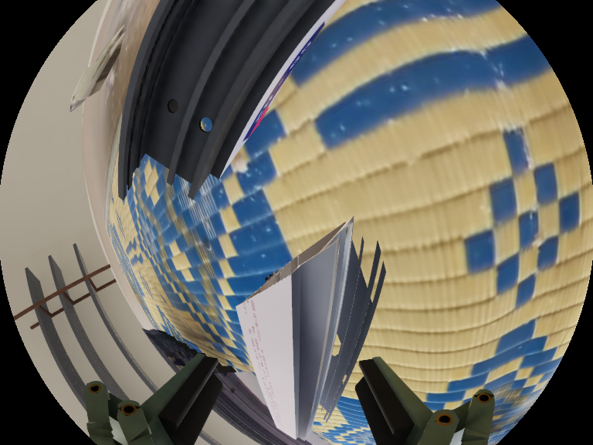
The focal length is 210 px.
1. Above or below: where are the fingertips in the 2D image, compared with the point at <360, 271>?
below
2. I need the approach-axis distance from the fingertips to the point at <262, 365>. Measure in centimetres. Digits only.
1.3
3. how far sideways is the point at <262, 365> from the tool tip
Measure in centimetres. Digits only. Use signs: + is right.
-1.8
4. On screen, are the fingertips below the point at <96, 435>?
no
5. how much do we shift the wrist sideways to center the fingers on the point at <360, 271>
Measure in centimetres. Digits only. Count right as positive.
+4.0
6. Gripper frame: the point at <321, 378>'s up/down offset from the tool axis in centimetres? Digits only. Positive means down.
+3.6
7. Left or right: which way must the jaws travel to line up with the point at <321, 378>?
right
